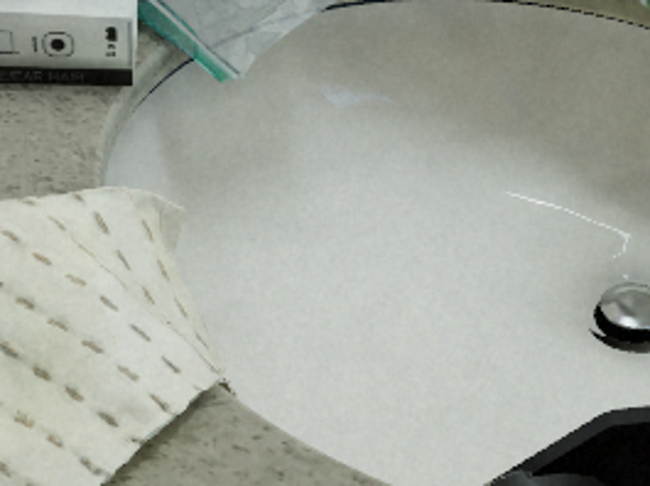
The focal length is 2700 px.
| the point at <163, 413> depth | 1.10m. |
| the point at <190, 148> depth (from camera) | 1.34m. |
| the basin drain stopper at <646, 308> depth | 1.38m. |
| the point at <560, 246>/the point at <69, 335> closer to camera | The point at <69, 335>. |
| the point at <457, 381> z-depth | 1.32m. |
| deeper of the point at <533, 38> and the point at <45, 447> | The point at <533, 38>. |
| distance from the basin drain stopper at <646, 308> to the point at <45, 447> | 0.40m. |
